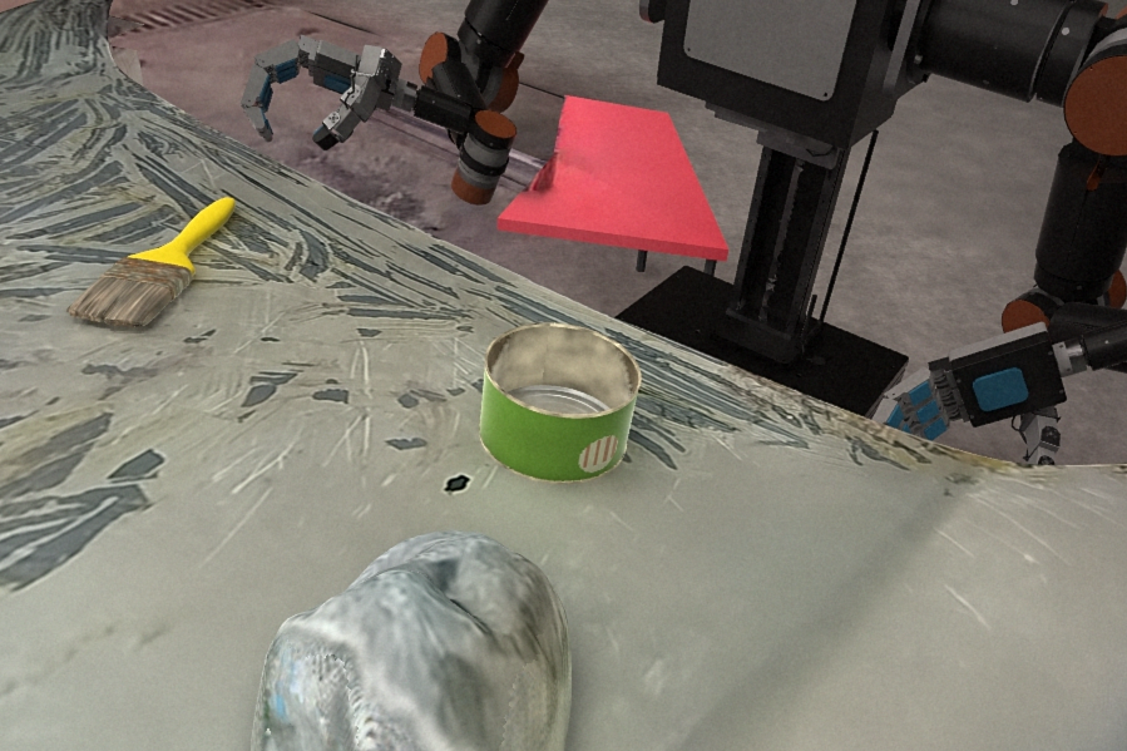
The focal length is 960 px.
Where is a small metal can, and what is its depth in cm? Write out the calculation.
Location: (532, 429)
Edge pixels: (482, 396), (634, 410)
Size in pixels = √((634 − 482)² + (410 − 396)²) = 153 px
True size ≈ 9.6 cm
Distance from the camera = focal length × true size ÷ size in pixels = 960 × 9.6 ÷ 153 = 60.2 cm
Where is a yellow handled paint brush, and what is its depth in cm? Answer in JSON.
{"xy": [136, 285], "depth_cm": 68.5}
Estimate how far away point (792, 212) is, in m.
1.71
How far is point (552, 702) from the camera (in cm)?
44.7
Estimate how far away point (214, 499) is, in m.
0.56
